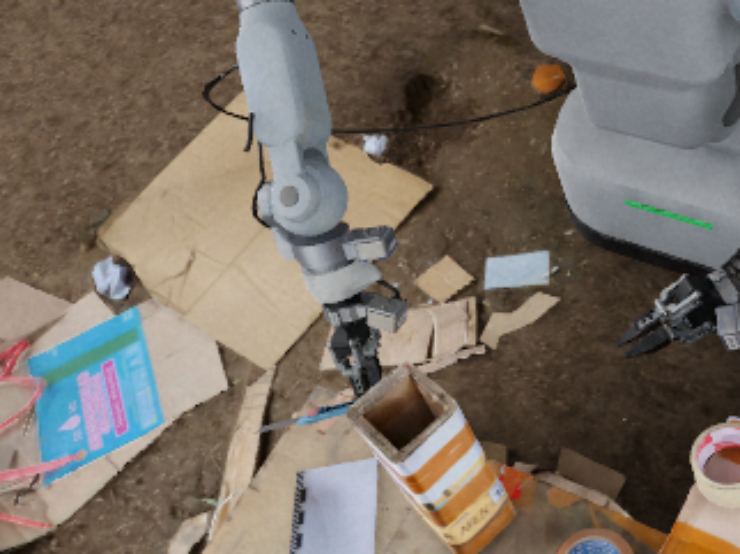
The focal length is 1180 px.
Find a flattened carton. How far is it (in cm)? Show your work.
Position in the image: (162, 380)
Edge pixels: (39, 422), (206, 334)
Size in the image = sqrt((206 - 39)**2 + (422 - 334)**2) = 189 px
Physical size ~ 35.7 cm
Distance from the camera = focal length * physical size / size in the image = 1180 * 35.7 / 189 = 222.9 cm
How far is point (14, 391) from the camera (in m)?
2.307
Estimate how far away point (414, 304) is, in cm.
220.7
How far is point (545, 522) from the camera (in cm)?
155.3
